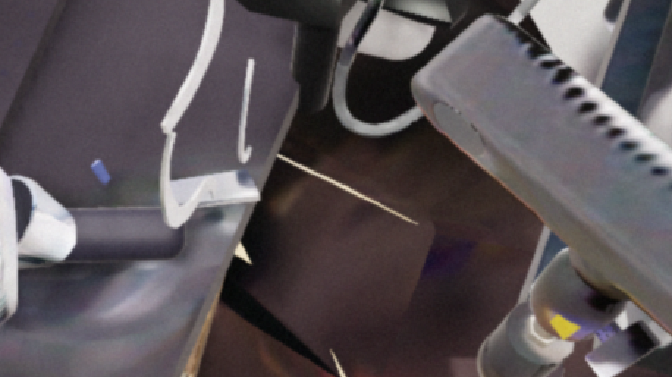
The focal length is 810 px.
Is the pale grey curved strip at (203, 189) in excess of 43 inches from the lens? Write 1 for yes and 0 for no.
0
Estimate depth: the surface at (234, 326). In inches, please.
47.4 inches
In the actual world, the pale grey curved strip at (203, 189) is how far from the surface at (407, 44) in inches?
7.1 inches
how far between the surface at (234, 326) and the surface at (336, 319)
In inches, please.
6.1 inches
